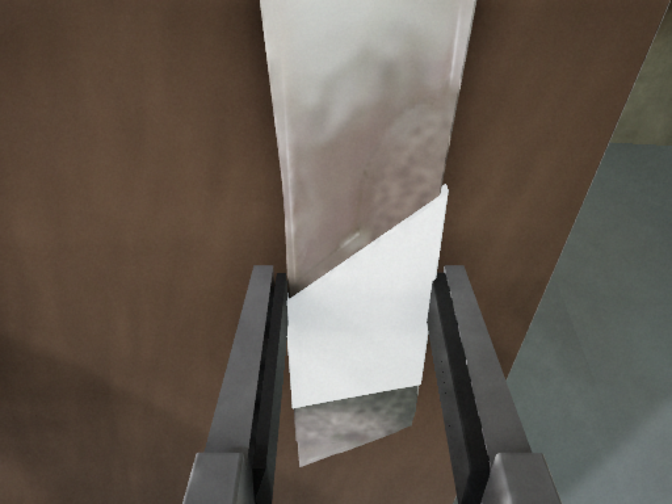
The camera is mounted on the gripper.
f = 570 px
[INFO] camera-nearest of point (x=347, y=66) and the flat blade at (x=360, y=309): point (x=347, y=66)
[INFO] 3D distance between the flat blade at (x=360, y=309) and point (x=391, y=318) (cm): 0.7
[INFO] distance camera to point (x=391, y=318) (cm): 12.2
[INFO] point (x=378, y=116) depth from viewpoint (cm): 9.5
